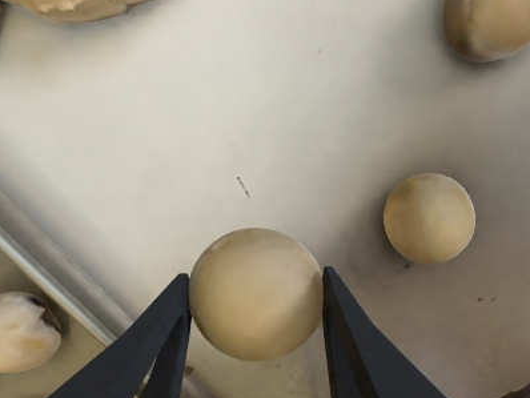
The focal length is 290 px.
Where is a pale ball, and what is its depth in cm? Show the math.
Location: (434, 233)
Edges: (409, 178), (449, 259)
Apparent span = √((449 - 409)² + (259 - 178)²) = 90 px
Real span ≈ 5.2 cm
Depth = focal length · real span / apparent span = 290 · 5.2 / 90 = 16.8 cm
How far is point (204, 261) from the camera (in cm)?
10.6
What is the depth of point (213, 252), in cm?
10.6
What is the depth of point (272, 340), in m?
0.104
